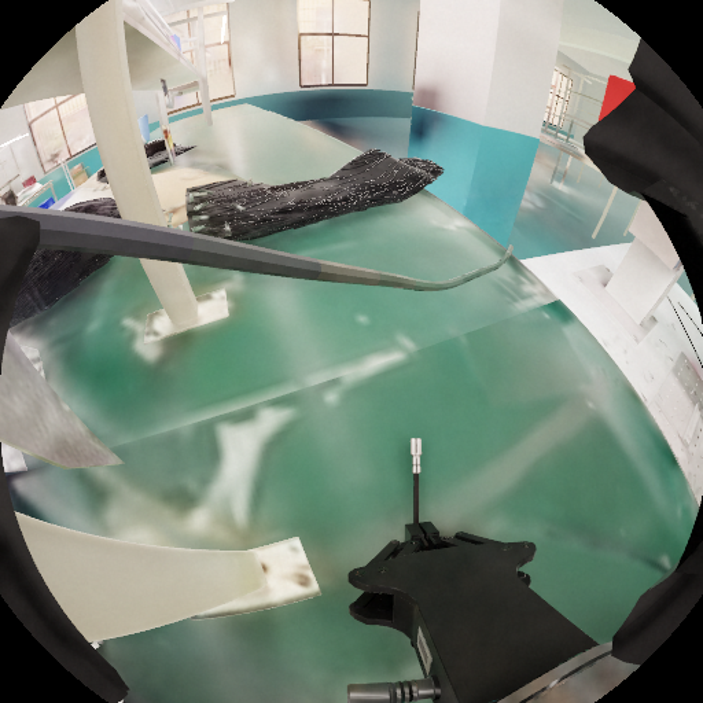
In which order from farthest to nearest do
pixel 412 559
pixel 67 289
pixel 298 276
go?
pixel 67 289
pixel 412 559
pixel 298 276

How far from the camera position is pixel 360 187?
0.456 metres

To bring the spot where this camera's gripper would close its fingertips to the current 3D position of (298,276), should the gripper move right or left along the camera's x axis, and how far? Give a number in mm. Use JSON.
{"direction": "left", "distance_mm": 59}

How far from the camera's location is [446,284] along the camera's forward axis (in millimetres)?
214

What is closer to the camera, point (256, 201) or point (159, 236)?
point (159, 236)

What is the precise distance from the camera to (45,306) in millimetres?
323

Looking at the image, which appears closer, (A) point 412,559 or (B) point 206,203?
(A) point 412,559

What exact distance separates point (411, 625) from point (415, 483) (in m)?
0.108

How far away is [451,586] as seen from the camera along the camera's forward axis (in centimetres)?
8.3

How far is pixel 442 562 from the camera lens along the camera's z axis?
0.104 m

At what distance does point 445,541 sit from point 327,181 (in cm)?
54.8

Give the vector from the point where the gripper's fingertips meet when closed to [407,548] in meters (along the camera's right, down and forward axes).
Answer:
(-0.014, -0.017, -0.038)

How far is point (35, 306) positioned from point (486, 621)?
67.8cm

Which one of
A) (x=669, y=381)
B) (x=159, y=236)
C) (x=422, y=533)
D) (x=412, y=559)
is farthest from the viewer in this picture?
(x=669, y=381)

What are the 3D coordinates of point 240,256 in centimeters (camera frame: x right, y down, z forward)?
(-2.8, -2.4, 6.8)

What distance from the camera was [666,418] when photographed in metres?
0.243

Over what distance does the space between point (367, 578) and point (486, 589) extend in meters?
0.048

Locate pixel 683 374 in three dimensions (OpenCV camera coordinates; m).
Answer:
(0.606, 0.041, 0.288)

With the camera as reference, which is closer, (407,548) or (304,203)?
(407,548)

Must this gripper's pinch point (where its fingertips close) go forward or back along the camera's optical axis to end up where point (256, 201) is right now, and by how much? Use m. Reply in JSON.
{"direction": "forward", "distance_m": 0.227}

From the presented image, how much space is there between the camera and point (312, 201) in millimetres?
408

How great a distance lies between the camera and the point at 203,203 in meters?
0.361

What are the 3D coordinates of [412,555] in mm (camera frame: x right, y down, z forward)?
(29, 97, 115)

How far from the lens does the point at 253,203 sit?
38.8 cm

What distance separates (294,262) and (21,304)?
60.5cm

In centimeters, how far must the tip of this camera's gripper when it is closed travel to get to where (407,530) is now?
1.7

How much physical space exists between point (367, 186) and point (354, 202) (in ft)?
0.252
